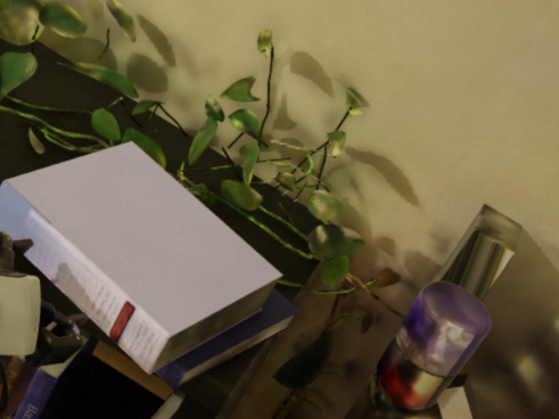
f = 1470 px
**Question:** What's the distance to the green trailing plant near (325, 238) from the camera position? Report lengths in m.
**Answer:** 1.71

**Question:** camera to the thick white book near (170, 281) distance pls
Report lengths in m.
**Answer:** 1.43

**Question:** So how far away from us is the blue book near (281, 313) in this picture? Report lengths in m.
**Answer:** 1.56

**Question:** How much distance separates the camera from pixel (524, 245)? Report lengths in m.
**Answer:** 1.76

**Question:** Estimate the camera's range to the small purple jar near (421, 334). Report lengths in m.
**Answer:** 1.60

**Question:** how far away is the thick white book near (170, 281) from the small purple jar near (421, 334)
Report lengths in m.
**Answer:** 0.31

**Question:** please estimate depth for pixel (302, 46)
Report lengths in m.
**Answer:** 1.75

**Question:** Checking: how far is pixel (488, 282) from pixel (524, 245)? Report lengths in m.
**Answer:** 0.08

